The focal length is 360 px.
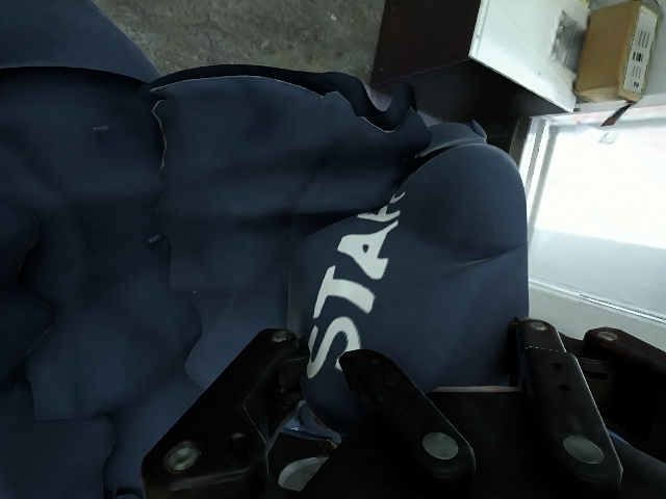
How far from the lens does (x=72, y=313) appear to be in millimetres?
149

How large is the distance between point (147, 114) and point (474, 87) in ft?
3.834

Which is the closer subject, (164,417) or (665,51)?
(164,417)

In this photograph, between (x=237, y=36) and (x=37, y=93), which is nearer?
(x=37, y=93)

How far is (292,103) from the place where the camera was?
156 mm

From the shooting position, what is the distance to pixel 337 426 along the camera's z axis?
94 mm

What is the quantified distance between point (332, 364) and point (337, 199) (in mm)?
87

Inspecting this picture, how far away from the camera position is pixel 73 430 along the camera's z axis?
14.9cm

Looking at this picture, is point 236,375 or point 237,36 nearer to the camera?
point 236,375

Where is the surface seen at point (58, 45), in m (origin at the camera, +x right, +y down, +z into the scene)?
(-0.105, -0.078, 0.139)

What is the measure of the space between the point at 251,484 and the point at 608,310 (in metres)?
1.437

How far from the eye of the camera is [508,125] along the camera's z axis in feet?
5.031

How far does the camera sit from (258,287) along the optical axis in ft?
0.606

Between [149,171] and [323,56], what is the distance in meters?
1.188

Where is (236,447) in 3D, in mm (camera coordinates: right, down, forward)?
(-20, 41, 74)

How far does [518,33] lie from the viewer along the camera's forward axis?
3.199ft

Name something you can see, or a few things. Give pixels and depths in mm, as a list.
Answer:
- cardboard box (612, 64): 1078 mm

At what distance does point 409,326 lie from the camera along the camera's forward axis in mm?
97
